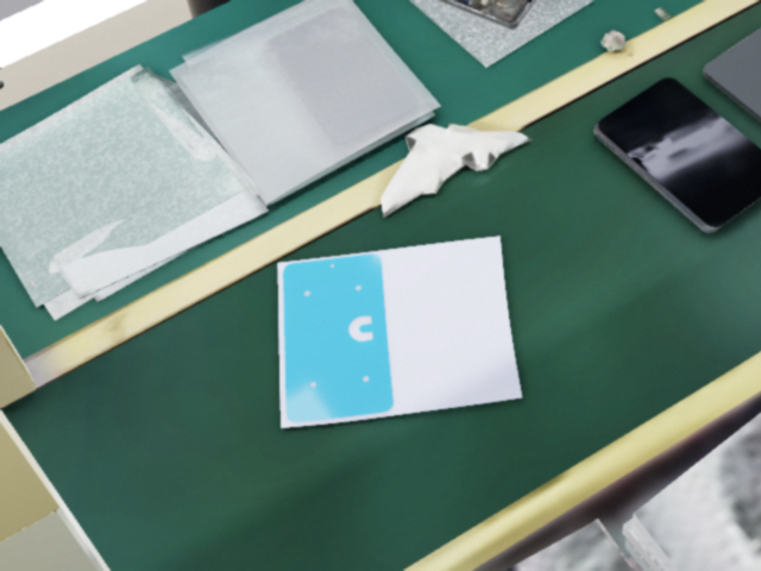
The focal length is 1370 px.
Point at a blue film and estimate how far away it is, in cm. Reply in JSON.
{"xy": [327, 334], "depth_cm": 145.9}
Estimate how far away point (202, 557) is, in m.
1.332
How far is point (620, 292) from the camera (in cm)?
147.6
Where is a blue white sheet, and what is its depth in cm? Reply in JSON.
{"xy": [436, 295], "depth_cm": 148.2}
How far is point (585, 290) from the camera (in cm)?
148.0
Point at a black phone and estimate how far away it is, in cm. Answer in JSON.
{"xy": [721, 164], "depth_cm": 154.7}
